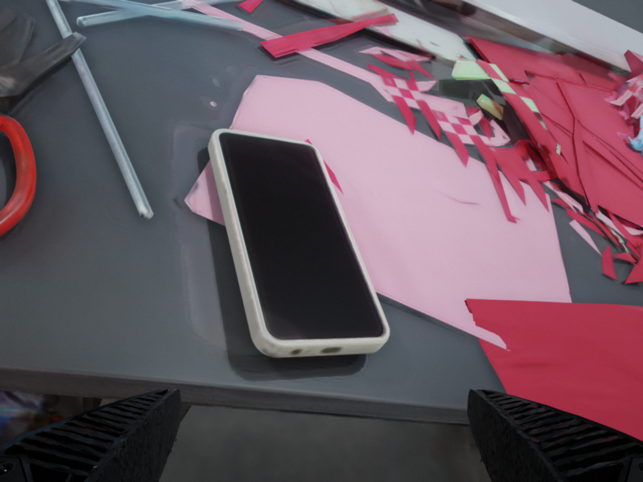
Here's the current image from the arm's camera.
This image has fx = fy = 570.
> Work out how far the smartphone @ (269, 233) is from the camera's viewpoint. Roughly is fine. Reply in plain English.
Roughly 13 inches from the viewpoint.
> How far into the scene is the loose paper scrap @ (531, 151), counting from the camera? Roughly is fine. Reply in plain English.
Looks like 23 inches.
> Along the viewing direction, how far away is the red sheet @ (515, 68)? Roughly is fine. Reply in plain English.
26 inches from the camera.
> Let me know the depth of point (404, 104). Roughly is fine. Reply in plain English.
The depth is 21 inches.
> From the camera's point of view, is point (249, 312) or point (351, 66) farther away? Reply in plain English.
That would be point (351, 66).
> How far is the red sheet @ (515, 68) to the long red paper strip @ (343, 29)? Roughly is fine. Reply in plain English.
It comes to 9 inches.
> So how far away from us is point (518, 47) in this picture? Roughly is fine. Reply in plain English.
I'd estimate 28 inches.
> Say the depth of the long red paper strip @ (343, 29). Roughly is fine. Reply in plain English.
The camera is 22 inches from the long red paper strip @ (343, 29).
